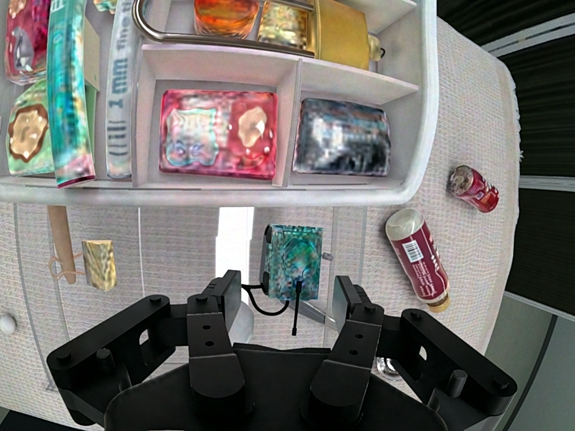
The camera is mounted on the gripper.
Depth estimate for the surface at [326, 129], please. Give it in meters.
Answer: Roughly 0.122m.
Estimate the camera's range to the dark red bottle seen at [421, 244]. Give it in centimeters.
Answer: Roughly 32.7cm.
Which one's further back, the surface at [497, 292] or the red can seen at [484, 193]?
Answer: The surface at [497, 292].
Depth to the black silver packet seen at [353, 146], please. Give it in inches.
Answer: Roughly 5.0in.
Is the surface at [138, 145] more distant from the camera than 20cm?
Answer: No.
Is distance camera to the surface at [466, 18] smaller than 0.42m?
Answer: No.
